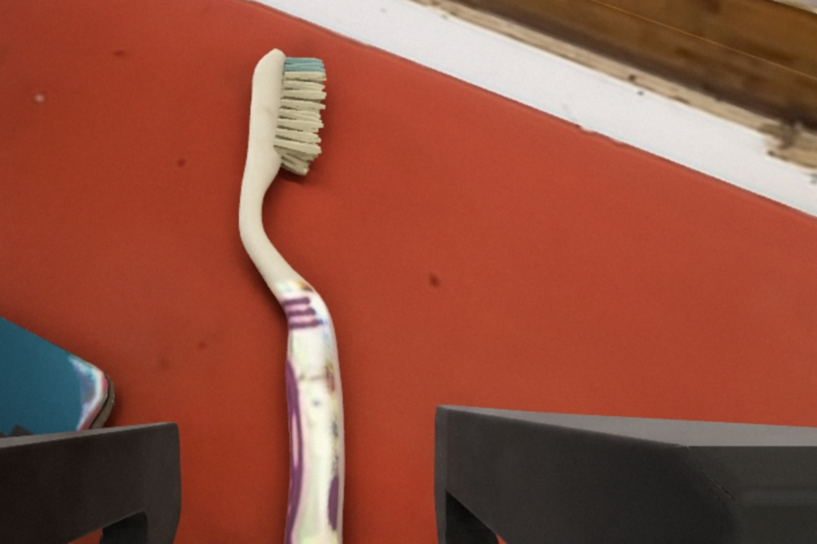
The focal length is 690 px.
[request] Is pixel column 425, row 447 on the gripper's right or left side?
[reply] Right.
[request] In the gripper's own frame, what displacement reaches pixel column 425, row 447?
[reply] Shift 20 mm right, 16 mm down and 38 mm forward.
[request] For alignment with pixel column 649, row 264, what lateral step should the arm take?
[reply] It comes to 73 mm right.
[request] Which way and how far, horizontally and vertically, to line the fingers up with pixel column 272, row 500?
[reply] 10 mm left and 24 mm down.
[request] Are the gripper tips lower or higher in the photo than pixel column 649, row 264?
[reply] In the photo, the gripper tips appear lower than pixel column 649, row 264.
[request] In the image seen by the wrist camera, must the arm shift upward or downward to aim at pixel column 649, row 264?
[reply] Up, in the camera frame.
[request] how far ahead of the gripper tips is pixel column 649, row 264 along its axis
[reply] That'd be 61 mm.
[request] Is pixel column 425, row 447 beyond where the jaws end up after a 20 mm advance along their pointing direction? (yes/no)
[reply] Yes
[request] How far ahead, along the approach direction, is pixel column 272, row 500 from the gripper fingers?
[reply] Around 32 mm to go.
